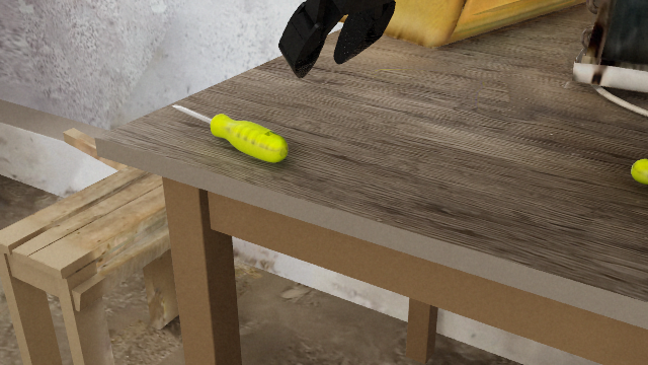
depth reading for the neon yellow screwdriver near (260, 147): 24.4 inches.
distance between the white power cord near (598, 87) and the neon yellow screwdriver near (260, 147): 15.7 inches.
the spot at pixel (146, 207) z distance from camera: 50.6 inches.
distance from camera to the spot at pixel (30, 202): 84.2 inches.
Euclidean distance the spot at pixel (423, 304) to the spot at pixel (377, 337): 7.6 inches.
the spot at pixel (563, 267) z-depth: 19.2 inches.
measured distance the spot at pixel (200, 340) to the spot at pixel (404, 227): 13.9 inches.
